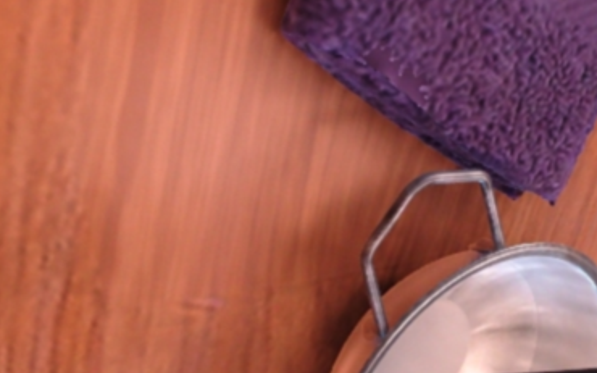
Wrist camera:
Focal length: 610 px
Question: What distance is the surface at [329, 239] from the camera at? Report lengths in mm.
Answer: 148 mm

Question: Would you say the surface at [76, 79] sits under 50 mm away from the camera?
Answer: Nope

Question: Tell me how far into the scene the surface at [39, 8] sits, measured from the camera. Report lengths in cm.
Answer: 9.7 cm

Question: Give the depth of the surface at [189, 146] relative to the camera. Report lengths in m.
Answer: 0.119 m

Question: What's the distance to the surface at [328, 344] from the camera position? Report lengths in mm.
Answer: 161 mm

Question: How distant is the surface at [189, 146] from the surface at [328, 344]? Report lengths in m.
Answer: 0.071 m

